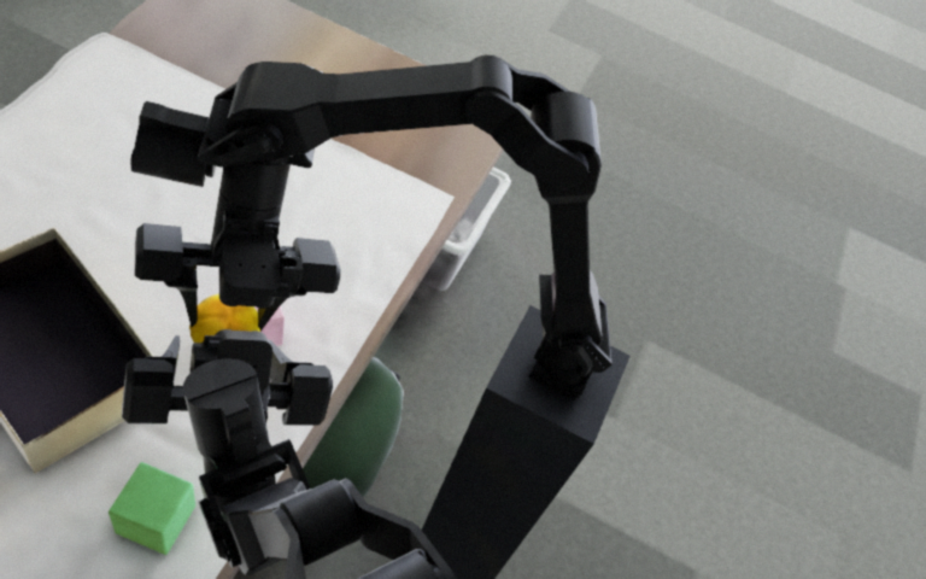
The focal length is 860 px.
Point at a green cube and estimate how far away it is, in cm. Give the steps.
Position in the image: (140, 514)
Edge pixels: (137, 542), (167, 473)
Size in the image = √((167 - 137)² + (542 - 473)²) = 75 px
Actual size ≈ 7.8 cm
Depth = focal length · actual size / size in the image = 860 · 7.8 / 75 = 89.4 cm
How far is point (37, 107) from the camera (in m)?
1.201
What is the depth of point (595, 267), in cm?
225.6
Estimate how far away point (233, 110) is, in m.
0.684
